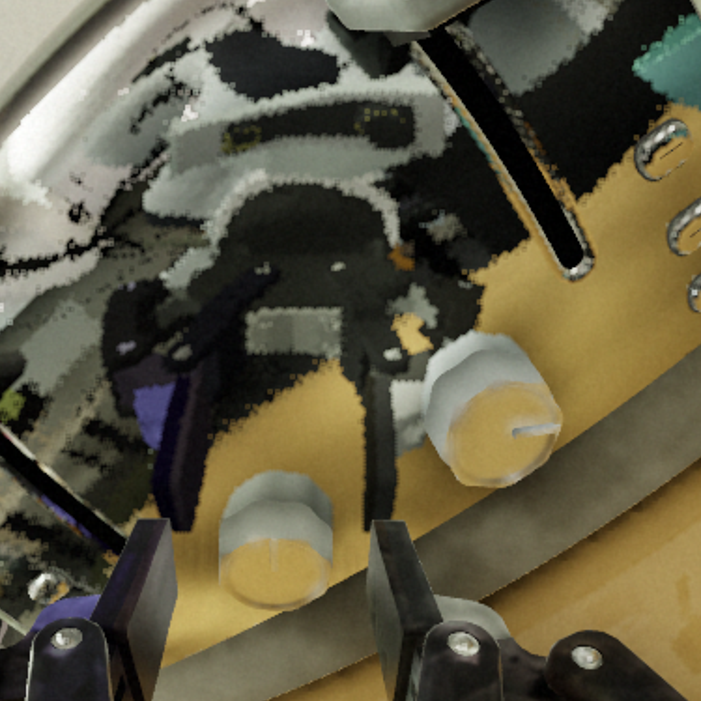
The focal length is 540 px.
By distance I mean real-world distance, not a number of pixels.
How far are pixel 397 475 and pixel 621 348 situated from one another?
0.06m

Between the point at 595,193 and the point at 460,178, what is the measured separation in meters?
0.03

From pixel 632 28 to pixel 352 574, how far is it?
0.14m

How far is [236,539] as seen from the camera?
0.11 metres

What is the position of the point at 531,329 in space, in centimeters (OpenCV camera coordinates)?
(3.7, -0.5, 10.6)

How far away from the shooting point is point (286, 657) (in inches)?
5.44

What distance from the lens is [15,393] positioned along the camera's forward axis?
0.10 metres

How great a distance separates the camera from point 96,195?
0.09 m

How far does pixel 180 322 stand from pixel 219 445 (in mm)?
28

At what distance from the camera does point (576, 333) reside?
107 mm

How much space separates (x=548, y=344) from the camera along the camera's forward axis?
108mm

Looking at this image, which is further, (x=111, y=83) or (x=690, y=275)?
(x=690, y=275)

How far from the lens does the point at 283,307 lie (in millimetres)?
98

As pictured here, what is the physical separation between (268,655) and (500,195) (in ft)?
0.44

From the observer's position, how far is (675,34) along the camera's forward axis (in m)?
0.08

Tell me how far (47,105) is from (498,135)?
85 mm

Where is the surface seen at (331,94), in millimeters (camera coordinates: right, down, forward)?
(-2, -43, 85)

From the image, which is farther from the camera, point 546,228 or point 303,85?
point 546,228

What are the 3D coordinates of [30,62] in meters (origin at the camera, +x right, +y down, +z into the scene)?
(-0.062, -0.062, 0.087)

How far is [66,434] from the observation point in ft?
0.34

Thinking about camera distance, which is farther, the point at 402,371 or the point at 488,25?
the point at 402,371
